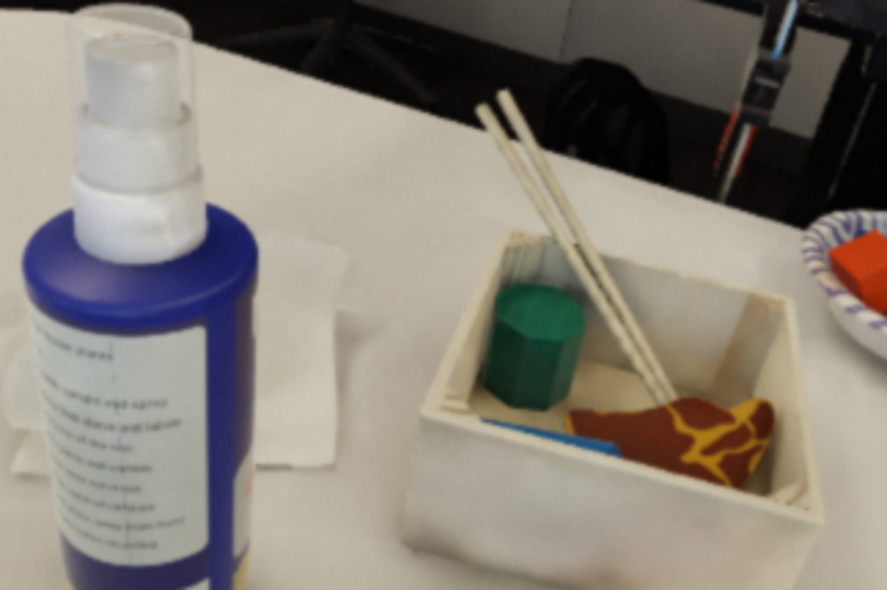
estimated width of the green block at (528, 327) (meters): 0.041
